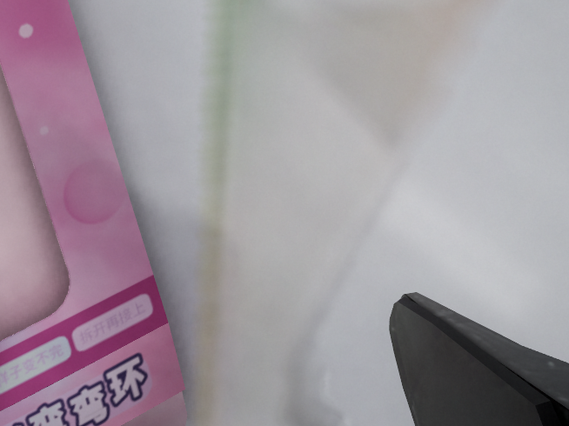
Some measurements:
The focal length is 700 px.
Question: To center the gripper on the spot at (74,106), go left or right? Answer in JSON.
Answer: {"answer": "left"}

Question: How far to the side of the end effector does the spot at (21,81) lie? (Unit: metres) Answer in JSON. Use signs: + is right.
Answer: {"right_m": -0.039}

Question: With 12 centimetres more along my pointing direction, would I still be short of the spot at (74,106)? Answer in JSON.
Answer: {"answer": false}

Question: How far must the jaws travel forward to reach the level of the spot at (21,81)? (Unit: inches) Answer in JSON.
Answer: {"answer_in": 2.5}

